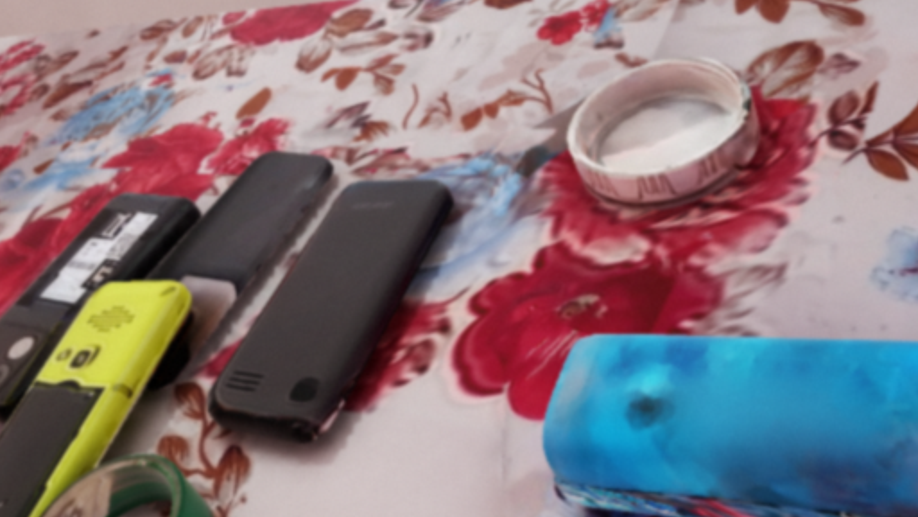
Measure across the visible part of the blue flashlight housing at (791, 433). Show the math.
True size: about 3.6 cm
Endpoints: (789, 506), (796, 337)
Size in the image = sqrt((796 - 789)^2 + (506 - 337)^2) = 169 px
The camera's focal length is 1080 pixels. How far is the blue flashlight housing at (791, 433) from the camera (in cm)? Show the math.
Depth = focal length * true size / size in the image = 1080 * 3.6 / 169 = 23.0 cm
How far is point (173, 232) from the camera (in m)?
0.421
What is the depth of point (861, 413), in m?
0.216
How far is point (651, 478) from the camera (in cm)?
24.2
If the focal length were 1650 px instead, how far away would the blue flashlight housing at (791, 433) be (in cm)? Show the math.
Depth = focal length * true size / size in the image = 1650 * 3.6 / 169 = 35.1 cm
